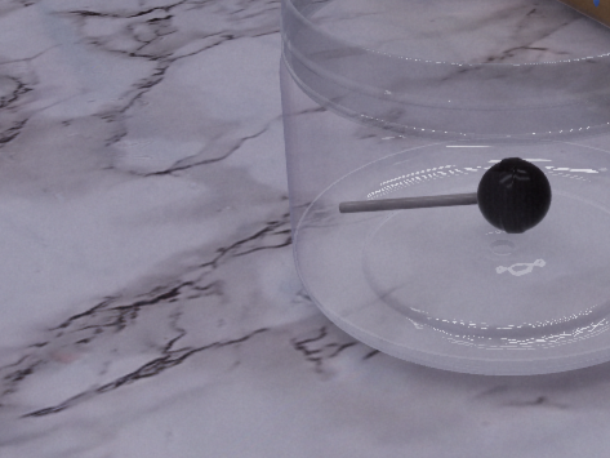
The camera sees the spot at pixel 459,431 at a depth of 270 mm.
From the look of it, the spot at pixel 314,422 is 274 mm from the camera.
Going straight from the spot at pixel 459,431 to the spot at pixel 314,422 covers 25 mm.
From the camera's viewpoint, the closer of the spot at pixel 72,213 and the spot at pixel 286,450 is the spot at pixel 286,450.
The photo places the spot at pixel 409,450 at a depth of 266 mm.
